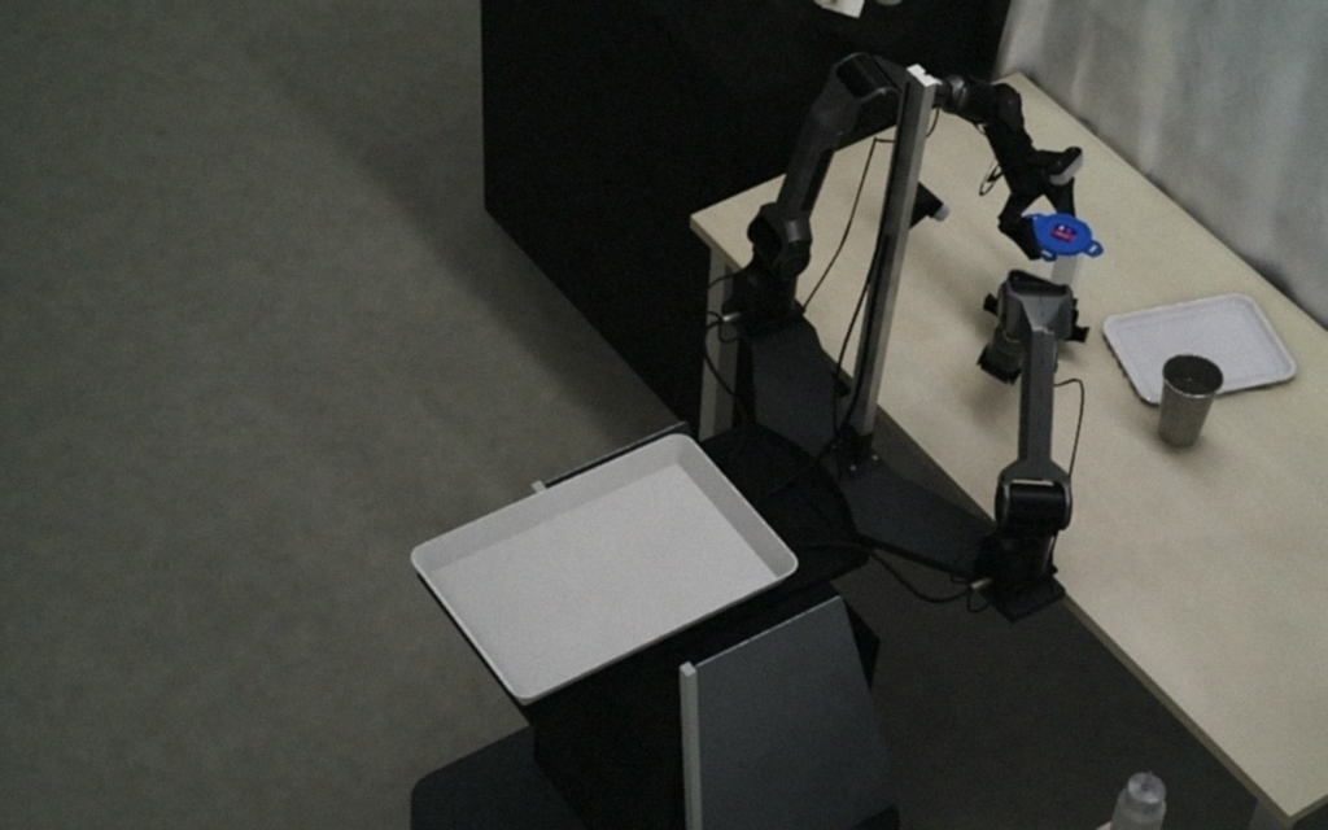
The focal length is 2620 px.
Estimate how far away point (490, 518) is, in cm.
362.8
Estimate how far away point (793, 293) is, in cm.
391.0
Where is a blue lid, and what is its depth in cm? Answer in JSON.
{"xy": [1049, 234], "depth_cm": 393.0}
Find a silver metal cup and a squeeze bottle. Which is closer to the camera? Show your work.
Silver metal cup: pixel (1201, 375), depth: about 384.3 cm
Squeeze bottle: pixel (1143, 803), depth: about 332.8 cm
Comparison: 332.8 < 384.3
Closer to the camera: squeeze bottle
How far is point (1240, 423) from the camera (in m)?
3.910
